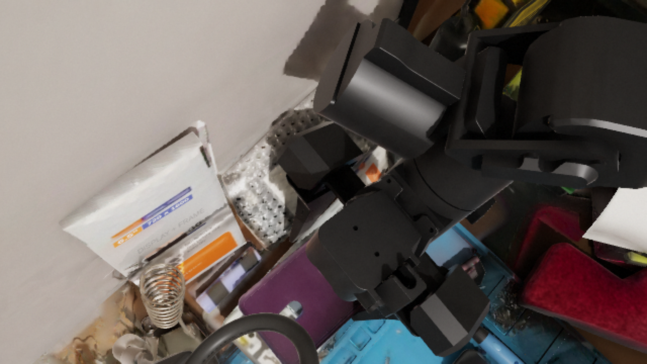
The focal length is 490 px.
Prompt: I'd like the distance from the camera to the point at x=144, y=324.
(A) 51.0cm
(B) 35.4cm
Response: (B) 35.4cm

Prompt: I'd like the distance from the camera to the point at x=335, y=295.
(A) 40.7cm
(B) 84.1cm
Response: (A) 40.7cm

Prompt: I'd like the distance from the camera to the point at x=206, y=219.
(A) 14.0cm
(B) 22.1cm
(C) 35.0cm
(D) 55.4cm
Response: (C) 35.0cm

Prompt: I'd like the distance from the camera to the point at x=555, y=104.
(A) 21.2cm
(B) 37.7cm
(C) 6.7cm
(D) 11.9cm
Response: (A) 21.2cm

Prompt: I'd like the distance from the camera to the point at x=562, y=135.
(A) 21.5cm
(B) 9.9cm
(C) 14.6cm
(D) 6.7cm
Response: (A) 21.5cm

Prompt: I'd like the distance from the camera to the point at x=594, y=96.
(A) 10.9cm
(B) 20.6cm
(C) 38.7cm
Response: (B) 20.6cm

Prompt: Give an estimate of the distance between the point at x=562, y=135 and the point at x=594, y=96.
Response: 2.0cm.

